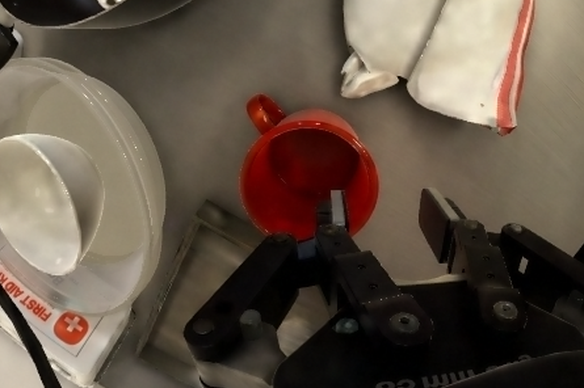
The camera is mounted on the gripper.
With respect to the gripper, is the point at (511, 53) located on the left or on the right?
right
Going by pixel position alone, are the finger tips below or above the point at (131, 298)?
above
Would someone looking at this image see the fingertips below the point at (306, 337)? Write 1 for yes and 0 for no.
0
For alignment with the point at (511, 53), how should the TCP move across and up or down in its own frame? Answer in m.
right: 0.122 / up: 0.084
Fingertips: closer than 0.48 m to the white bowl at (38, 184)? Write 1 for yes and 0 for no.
1
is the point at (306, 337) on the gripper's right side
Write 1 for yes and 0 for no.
0
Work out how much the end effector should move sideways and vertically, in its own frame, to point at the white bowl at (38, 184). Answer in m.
left: 0.323 / down: 0.032
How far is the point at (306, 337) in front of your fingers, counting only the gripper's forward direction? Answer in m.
0.119
